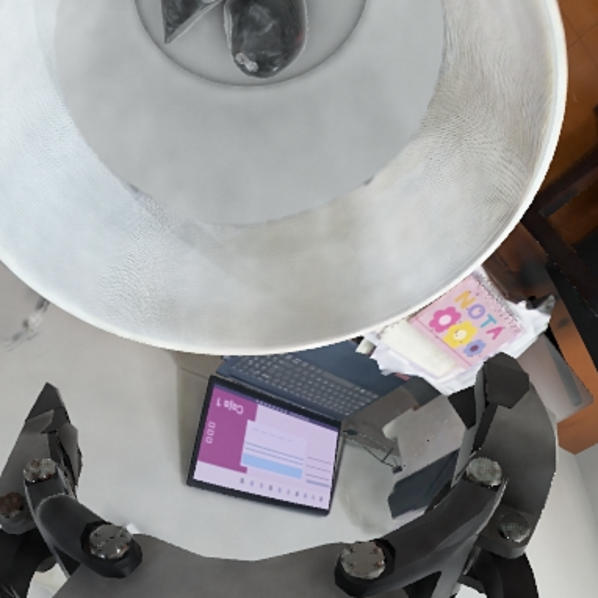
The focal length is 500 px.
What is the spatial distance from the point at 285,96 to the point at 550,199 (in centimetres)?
82.5

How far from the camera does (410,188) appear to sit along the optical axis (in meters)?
0.342

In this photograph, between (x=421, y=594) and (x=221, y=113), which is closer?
(x=421, y=594)

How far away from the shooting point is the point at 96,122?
1.176 ft

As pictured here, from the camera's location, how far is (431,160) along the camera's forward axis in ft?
1.085

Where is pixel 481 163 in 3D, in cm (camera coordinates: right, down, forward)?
(10.9, -8.3, 27.9)

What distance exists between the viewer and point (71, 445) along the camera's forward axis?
12.3 cm

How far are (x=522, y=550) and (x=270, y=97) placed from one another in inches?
20.94

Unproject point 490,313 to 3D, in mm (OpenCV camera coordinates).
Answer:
(328, 24, 806)

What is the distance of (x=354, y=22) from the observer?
0.502 m

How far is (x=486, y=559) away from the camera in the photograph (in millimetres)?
94

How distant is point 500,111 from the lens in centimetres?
25.5

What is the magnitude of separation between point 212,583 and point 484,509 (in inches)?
2.04

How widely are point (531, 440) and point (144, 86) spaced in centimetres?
47.3

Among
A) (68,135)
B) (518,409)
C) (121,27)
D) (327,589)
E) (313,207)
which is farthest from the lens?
(121,27)

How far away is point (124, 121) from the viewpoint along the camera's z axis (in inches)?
15.62

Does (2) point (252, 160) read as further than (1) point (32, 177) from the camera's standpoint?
Yes

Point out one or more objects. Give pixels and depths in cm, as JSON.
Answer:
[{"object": "pink notebook", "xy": [468, 337], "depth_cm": 84.9}]
